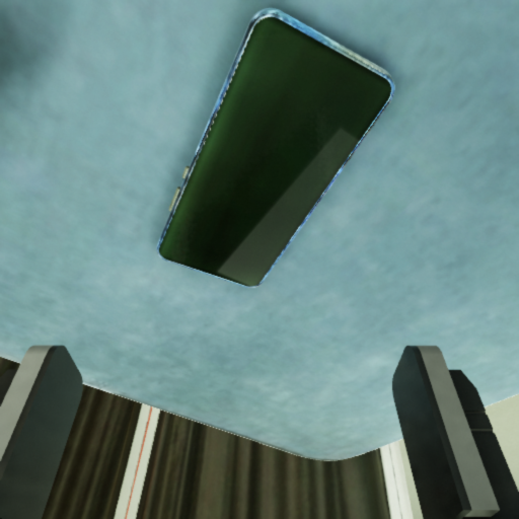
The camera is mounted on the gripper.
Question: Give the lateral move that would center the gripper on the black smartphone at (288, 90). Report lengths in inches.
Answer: 0.8 to the right

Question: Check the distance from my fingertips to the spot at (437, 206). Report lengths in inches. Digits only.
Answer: 7.4

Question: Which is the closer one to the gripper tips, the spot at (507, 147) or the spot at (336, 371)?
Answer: spot at (507, 147)

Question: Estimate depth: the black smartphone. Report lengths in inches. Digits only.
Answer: 7.8

